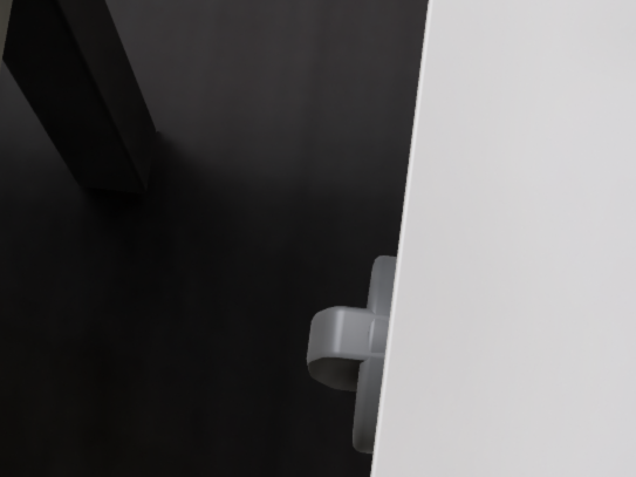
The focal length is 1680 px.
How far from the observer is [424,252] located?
0.274m

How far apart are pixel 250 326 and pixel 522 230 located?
56.9 centimetres

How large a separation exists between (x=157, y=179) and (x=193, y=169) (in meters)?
0.019

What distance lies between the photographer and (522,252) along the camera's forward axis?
0.274 meters

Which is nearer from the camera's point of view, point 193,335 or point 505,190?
point 505,190

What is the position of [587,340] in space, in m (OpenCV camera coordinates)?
(0.043, 0.016, 0.270)

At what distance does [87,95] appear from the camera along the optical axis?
70.7cm

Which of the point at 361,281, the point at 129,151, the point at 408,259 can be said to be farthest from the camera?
the point at 361,281

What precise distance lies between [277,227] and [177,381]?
93mm

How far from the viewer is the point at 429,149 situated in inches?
10.97

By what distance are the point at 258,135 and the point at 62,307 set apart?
0.133 m

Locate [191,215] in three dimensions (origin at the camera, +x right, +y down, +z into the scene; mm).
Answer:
(-64, -12, 853)

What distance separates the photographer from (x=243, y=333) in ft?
2.747

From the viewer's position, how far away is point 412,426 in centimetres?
26.8

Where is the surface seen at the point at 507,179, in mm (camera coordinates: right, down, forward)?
(31, -10, 277)

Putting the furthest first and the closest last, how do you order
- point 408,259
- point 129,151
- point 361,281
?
point 361,281 → point 129,151 → point 408,259

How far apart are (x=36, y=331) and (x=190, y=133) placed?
128 mm

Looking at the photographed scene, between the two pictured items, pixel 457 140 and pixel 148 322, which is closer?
pixel 457 140

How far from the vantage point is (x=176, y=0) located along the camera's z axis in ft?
2.891

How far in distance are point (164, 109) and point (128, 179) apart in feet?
0.175

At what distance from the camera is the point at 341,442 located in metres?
0.823

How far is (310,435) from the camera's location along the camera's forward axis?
0.824 metres

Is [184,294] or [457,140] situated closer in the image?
[457,140]
